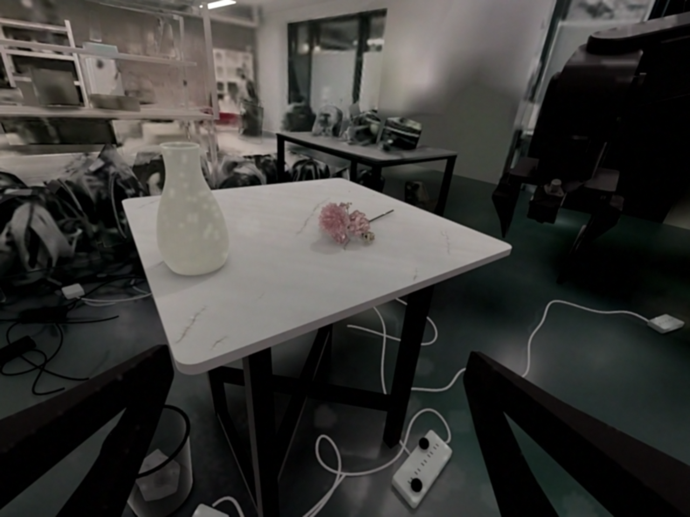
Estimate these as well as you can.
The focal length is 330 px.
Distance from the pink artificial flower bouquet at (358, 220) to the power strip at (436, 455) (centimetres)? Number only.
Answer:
81.5
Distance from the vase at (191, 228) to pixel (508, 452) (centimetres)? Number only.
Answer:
50.2
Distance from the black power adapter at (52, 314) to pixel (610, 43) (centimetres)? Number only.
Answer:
204.1
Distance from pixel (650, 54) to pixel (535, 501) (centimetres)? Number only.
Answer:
44.5
